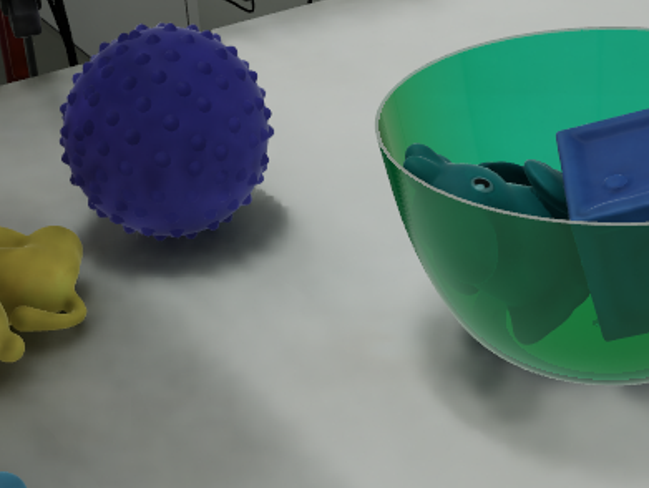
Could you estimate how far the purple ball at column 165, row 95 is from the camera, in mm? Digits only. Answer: 541
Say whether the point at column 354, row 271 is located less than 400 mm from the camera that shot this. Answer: No.
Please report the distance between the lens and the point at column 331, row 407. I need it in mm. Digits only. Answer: 485
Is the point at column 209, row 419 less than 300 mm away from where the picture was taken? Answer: No.
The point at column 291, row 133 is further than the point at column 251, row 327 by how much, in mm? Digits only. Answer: 144
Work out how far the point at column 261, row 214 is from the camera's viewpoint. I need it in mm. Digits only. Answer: 607
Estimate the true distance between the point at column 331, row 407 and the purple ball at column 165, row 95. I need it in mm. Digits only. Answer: 138
